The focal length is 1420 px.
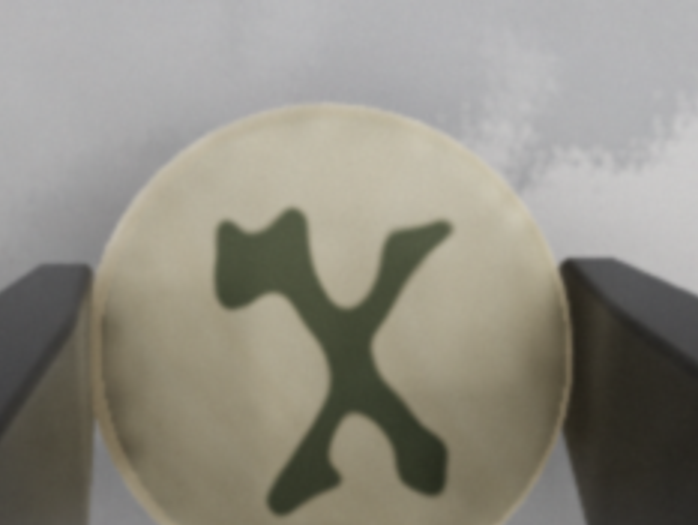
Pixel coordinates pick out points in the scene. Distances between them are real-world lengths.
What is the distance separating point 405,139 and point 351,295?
0.039ft

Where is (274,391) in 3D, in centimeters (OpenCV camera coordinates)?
(-0.5, 0.9, 10.3)

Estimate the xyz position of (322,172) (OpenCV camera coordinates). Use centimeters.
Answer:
(-0.2, -0.7, 10.4)

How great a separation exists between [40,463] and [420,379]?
0.03m

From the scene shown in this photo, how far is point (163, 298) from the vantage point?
0.335 feet

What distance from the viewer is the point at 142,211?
4.05 inches

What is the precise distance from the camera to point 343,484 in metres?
0.10

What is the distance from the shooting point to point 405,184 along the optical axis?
0.10 m

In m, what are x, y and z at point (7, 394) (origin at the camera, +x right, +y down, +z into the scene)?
(-0.019, 0.007, 0.079)

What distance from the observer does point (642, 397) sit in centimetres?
9.3

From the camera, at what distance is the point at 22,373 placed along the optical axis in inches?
3.24

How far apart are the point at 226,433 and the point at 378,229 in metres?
0.02

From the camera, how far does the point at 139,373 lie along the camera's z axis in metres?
0.10

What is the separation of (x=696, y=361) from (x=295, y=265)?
3.0cm

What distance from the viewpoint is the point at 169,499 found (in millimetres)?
102

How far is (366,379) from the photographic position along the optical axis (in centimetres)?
10.4
